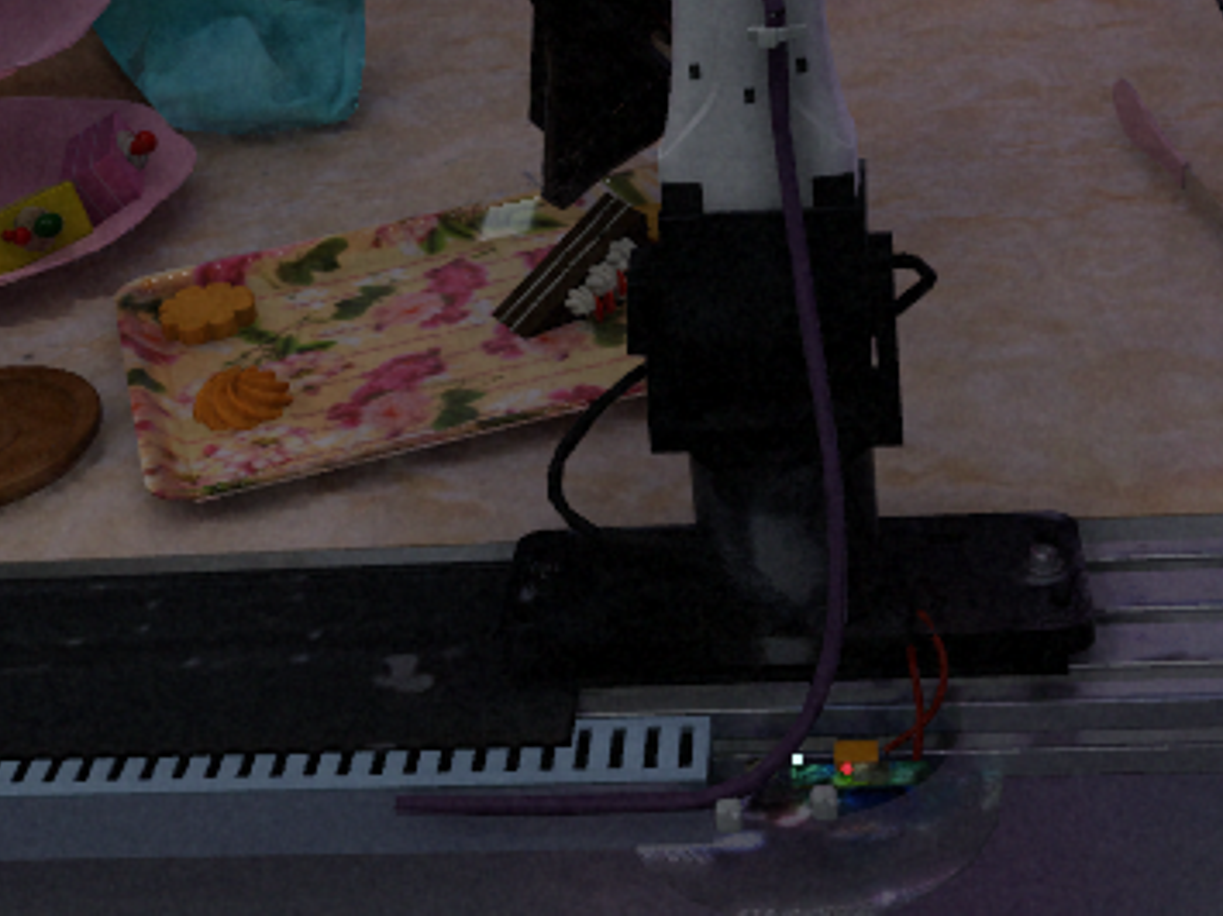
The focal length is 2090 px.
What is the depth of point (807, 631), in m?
0.69
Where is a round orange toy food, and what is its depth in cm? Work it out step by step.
Position in the image: (249, 394)
Opposite edges: (197, 397), (292, 397)
Apparent size = 292 − 197 = 95 px
True size ≈ 4.1 cm
Distance from the camera = focal length × true size ÷ apparent size = 2090 × 4.1 ÷ 95 = 90.2 cm
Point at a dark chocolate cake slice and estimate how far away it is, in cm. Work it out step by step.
Position in the image: (542, 304)
Opposite edges: (531, 336), (646, 213)
Apparent size = √((646 − 531)² + (336 − 213)²) = 168 px
True size ≈ 7.6 cm
Distance from the camera = focal length × true size ÷ apparent size = 2090 × 7.6 ÷ 168 = 94.5 cm
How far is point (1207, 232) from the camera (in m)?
0.95
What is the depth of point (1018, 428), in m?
0.82
